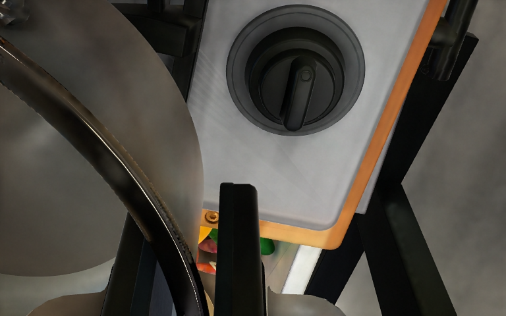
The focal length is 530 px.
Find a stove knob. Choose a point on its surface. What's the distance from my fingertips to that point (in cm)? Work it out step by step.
Where the fingertips would meet: at (202, 228), depth ~ 10.8 cm
Stove knob: at (291, 62), depth ~ 17.2 cm
Ahead = object depth - fingertip depth = 17.2 - 10.8 = 6.4 cm
Right of the fingertips ~ 2.3 cm
Down from the fingertips ~ -4.5 cm
Distance = sqrt(ahead**2 + right**2 + down**2) = sqrt(6.4**2 + 2.3**2 + (-4.5)**2) = 8.2 cm
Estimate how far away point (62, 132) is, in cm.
6.5
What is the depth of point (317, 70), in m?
0.174
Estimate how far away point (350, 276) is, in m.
1.000
